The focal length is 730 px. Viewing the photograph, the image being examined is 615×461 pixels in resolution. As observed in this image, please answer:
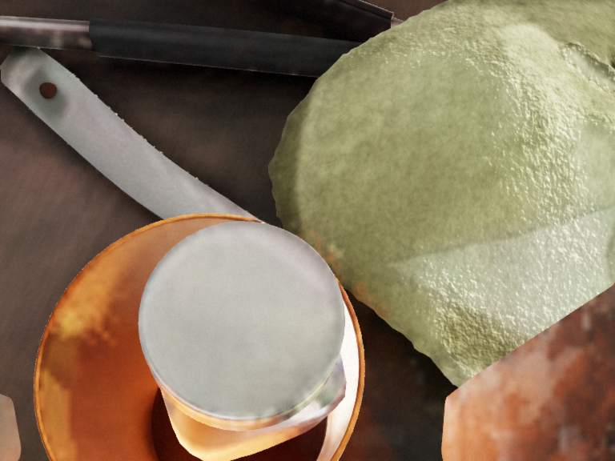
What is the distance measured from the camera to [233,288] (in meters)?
0.149

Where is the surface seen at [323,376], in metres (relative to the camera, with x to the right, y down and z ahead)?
(0.003, 0.029, 0.144)

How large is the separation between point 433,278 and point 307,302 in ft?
0.250

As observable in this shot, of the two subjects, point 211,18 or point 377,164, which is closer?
point 377,164

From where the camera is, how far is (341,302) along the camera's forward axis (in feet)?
0.491

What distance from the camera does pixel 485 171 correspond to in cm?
20.8

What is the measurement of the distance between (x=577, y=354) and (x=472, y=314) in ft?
0.495

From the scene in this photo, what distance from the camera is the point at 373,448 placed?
0.243m

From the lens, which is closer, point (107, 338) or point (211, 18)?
point (107, 338)

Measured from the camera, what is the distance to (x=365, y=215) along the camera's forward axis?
0.717ft

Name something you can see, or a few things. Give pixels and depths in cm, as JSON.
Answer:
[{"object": "utensil", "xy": [121, 155], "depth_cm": 28.0}]

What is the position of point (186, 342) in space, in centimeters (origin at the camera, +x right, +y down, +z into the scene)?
(-2.4, 2.2, 14.4)

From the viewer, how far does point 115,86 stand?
0.300 meters

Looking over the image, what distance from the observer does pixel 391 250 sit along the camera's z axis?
21.7 cm

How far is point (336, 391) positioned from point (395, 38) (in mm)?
113

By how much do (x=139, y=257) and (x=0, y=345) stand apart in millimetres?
100

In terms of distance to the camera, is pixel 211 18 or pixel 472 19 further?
pixel 211 18

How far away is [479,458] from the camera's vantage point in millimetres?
101
